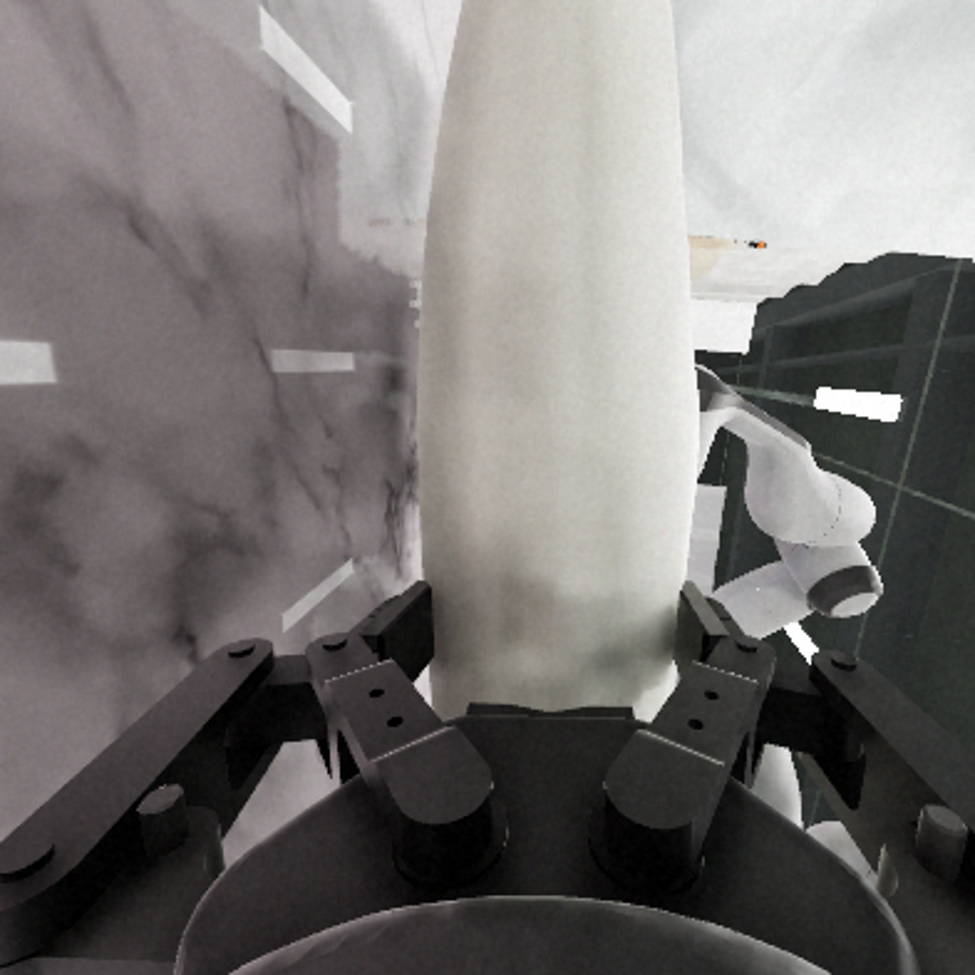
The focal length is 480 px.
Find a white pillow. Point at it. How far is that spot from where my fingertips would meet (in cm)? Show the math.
Where the fingertips would meet: pixel (552, 608), depth ≈ 15.7 cm
White pillow: pixel (571, 614), depth ≈ 11.4 cm
Ahead = object depth − fingertip depth = 11.4 − 15.7 = -4.3 cm
Right of the fingertips ≈ 0.4 cm
Down from the fingertips ≈ -0.8 cm
Straight-line distance = √(ahead² + right² + down²) = √((-4.3)² + 0.4² + (-0.8)²) = 4.4 cm
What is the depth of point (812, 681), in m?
0.104
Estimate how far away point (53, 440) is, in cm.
10.1
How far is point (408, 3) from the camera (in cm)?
24.7
